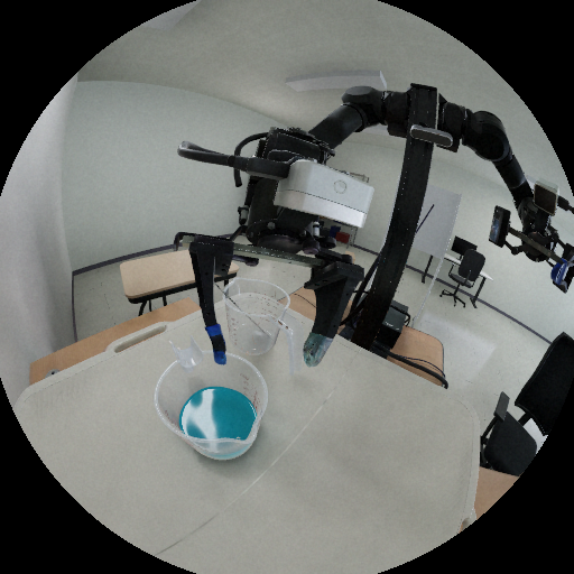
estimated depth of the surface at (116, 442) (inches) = 4.8
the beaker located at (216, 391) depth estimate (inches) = 7.6
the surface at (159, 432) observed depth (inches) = 6.1
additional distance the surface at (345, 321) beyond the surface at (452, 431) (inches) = 17.9
